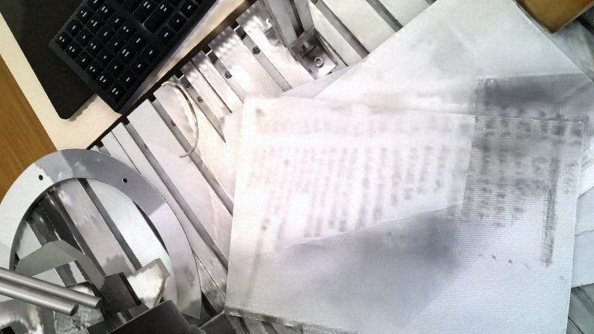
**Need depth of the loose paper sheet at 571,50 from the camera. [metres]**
0.294 m

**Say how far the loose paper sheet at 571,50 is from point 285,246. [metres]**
0.307 m

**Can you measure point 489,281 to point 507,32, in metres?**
0.222 m

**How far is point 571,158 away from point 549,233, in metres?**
0.066 m

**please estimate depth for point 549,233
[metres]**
0.282 m

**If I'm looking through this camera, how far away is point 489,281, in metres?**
0.288 m

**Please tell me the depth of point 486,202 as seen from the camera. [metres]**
0.294 m

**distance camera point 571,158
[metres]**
0.283 m

